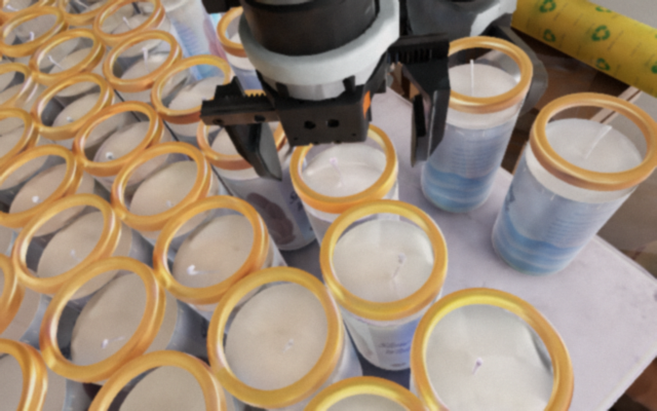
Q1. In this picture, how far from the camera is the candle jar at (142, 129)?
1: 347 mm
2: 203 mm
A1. 1

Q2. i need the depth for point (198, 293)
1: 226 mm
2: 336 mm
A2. 1

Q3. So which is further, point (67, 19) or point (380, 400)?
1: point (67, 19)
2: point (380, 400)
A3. 1

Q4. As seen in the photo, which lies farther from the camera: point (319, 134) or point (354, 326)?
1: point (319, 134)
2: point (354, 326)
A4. 2

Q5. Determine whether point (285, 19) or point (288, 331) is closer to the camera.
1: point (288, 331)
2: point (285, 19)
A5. 2

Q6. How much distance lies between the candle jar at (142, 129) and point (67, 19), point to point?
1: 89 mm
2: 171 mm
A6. 2

